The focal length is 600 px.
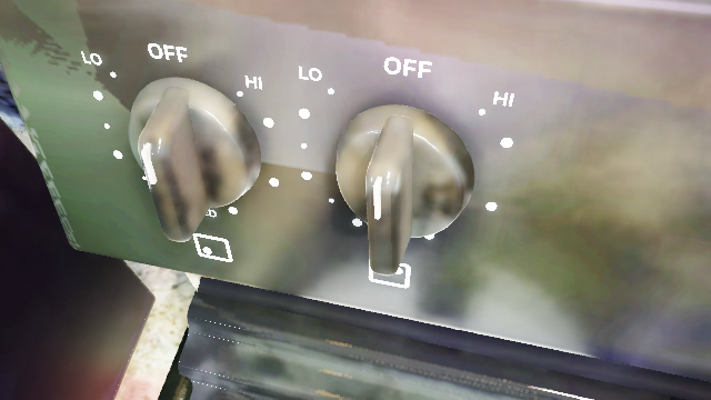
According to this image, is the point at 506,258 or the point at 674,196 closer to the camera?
the point at 674,196

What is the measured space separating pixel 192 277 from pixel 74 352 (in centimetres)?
9.1

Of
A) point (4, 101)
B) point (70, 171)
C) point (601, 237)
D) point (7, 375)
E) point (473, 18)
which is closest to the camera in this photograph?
point (473, 18)

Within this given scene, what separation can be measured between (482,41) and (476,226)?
66 millimetres

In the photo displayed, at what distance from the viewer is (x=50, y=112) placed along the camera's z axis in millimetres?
216

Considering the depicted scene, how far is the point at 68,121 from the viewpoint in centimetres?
21.7

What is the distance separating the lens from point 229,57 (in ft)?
0.594

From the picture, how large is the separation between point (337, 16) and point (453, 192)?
0.198 ft

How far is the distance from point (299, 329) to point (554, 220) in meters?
0.218

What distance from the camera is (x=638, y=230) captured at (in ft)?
0.602

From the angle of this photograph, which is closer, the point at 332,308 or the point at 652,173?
the point at 652,173

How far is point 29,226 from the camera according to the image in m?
0.318

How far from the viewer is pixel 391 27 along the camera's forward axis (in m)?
0.161

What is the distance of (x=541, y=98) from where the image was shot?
163 millimetres

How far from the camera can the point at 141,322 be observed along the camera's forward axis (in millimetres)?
460

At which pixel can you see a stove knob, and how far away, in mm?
(381,145), 163 mm

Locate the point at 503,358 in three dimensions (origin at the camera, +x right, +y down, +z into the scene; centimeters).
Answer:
(8.6, 9.2, 34.9)

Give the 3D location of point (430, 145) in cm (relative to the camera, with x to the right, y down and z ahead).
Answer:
(2.1, -1.5, 16.9)
